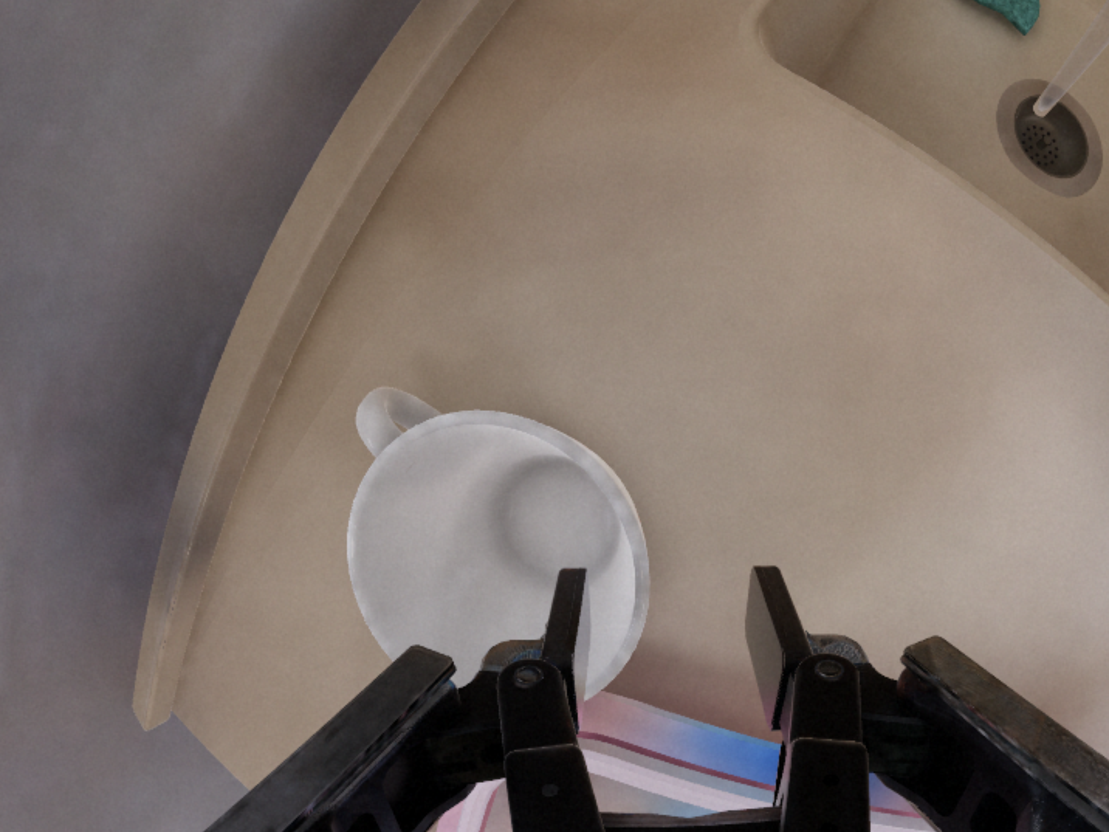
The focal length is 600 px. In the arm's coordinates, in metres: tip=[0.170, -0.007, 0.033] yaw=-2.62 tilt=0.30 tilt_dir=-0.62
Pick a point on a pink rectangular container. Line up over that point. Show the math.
Pink rectangular container: at (693, 733)
Spot straight below the gripper: (686, 522)
Offset right in the picture ≈ 0.006 m
Offset up in the picture ≈ -0.070 m
Picture right, in the arm's axes = (cos(yaw), sin(yaw)) = (cos(-2.62), sin(-2.62)) = (-0.867, -0.498)
Picture up, in the arm's axes = (-sin(yaw), cos(yaw)) = (0.498, -0.867)
Move = offset right * picture right + offset up * picture up = 0.006 * (-0.867, -0.498) + (-0.070) * (0.498, -0.867) = (-0.040, 0.058) m
Goal = tip + move = (0.170, -0.007) + (-0.040, 0.058) = (0.130, 0.051) m
Length of the move = sqrt((-0.040)^2 + 0.058^2) = 0.070 m
Already lined up (within 0.02 m)? 0.070 >= 0.02, so no
